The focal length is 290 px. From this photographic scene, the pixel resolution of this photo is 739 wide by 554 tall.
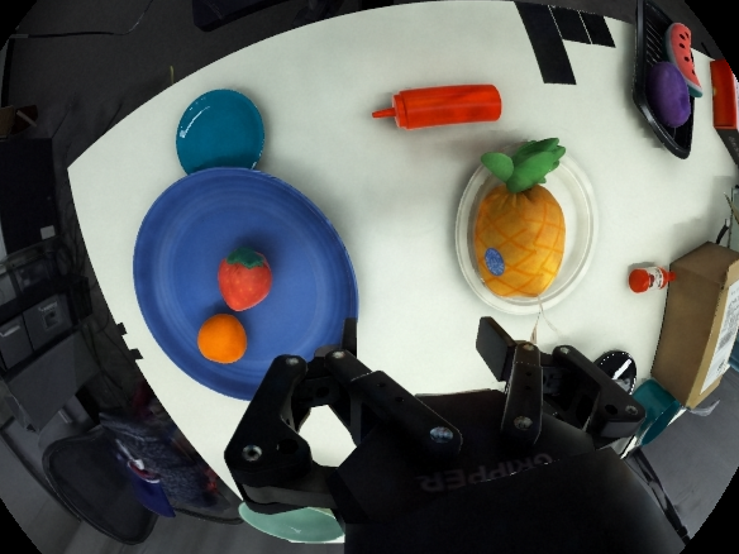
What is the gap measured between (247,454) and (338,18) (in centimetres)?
32.9

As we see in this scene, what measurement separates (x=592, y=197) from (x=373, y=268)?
0.251 m

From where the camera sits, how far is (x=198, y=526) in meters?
0.751

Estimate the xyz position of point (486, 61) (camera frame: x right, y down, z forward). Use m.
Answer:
(0.118, -0.212, 0.218)

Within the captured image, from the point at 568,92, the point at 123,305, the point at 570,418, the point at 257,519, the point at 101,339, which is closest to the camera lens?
the point at 570,418

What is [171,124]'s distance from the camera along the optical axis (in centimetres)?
23.1

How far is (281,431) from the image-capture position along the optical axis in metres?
0.071

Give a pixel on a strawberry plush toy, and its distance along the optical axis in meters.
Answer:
(238, 280), 0.226 meters

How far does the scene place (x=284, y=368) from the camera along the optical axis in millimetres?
103

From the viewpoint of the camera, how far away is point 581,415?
9.3 cm

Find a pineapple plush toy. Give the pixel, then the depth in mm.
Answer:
[508, 225], 204 mm

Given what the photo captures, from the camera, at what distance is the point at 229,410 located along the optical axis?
0.347 metres

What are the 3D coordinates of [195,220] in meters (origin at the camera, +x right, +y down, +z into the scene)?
(-0.179, -0.058, 0.260)

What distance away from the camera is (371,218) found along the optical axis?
26.9 cm

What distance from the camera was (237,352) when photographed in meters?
0.268

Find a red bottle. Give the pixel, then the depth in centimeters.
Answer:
(406,114), 20.8 centimeters

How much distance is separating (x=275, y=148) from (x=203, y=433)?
429mm

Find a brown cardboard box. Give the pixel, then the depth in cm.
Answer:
[675, 361], 28.4 cm

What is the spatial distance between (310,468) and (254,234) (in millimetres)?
240

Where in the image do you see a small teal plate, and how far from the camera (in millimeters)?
[220, 130], 229 millimeters

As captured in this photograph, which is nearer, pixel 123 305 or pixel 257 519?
pixel 123 305

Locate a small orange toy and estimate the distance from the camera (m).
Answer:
(222,337), 0.254 m
